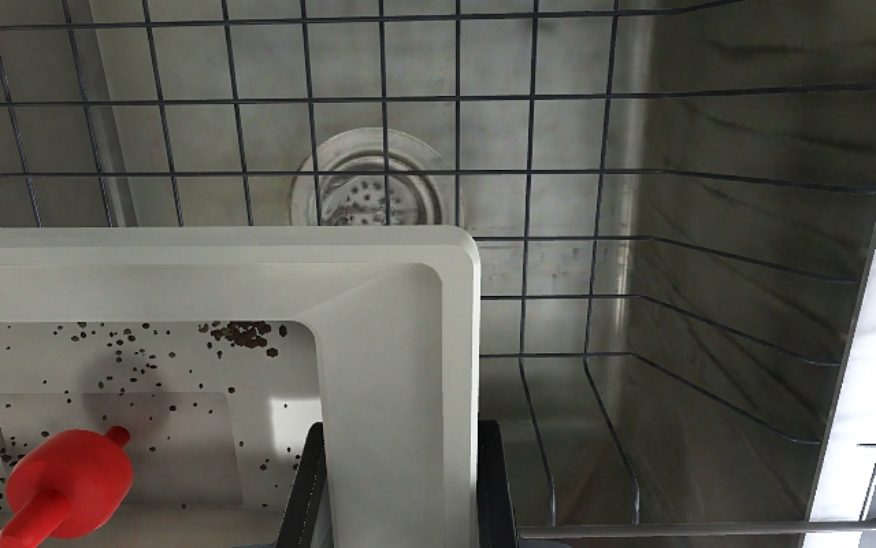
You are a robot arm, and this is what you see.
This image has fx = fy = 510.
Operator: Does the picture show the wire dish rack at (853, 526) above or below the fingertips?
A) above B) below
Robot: B
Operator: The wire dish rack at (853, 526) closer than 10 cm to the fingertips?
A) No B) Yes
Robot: A
